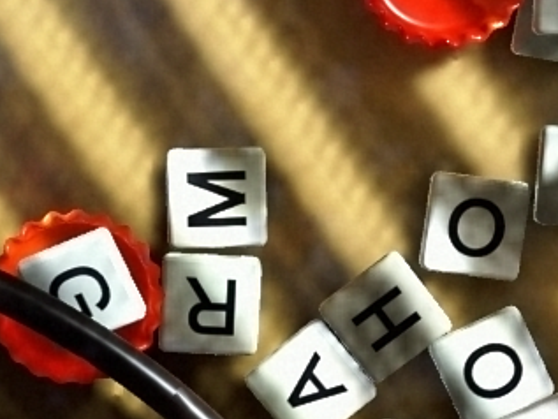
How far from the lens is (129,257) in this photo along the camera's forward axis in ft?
0.927

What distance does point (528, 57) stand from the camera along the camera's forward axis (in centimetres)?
28.2

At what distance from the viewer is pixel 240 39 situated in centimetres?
27.9

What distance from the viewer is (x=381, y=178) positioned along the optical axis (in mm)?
284

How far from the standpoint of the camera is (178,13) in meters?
0.278

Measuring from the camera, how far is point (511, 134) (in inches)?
11.18

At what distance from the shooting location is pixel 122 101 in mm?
280

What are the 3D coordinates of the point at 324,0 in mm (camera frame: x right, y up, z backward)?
(9, 39, -279)

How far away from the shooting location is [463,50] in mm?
281

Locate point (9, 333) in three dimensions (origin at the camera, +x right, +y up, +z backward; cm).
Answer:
(-5.1, -2.3, -28.0)

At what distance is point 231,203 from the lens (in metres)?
0.280

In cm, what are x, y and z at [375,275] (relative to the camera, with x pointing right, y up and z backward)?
(1.8, -1.2, -28.3)
